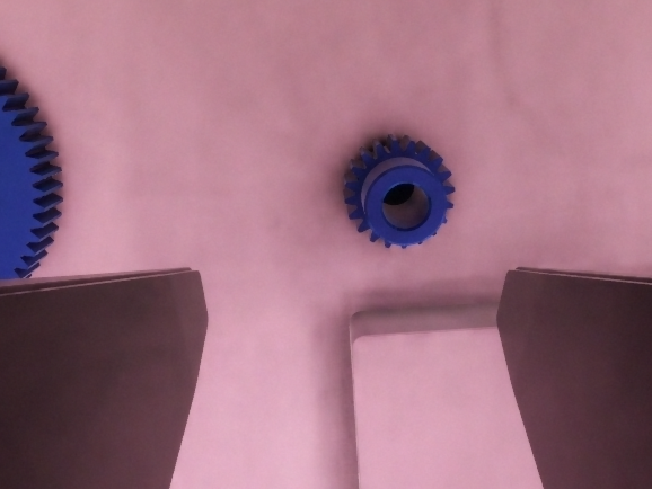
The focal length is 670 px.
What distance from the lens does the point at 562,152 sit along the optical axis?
14.1 centimetres

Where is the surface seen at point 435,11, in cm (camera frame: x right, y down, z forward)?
(2.2, -4.6, 13.3)

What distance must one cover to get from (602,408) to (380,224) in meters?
0.06

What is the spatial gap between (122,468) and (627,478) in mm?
51

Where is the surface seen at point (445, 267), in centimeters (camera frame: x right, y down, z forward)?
(2.6, 0.5, 14.7)

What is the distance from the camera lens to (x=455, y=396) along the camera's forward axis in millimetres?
141

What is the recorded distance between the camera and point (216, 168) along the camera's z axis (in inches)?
5.57

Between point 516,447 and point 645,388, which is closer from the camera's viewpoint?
point 645,388

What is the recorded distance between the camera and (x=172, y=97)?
0.451 ft

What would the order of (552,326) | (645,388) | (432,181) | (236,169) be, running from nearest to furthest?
(645,388) → (552,326) → (432,181) → (236,169)

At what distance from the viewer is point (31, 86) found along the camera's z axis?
0.14 m

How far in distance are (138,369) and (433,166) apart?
0.249 feet

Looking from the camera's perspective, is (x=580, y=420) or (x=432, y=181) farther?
(x=432, y=181)

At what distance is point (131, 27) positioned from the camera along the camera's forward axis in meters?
0.13

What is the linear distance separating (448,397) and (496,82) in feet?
0.22

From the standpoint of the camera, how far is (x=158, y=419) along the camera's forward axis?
0.271 feet

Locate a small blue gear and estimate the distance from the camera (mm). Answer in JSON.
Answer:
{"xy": [431, 183], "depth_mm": 122}

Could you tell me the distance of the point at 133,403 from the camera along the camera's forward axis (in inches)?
2.89
